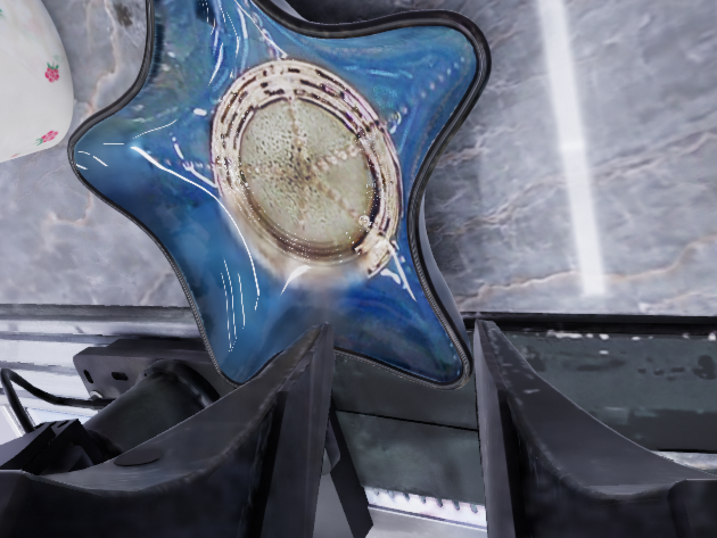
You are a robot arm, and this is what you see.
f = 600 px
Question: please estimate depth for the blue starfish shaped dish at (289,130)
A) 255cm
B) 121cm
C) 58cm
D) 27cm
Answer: D

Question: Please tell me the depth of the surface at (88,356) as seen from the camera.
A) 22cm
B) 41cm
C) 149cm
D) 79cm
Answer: B

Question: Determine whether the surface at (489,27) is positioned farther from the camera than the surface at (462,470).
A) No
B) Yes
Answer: A

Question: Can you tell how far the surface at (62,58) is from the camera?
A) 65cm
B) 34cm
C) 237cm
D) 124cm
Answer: B

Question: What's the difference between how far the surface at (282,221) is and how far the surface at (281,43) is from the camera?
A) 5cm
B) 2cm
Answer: A

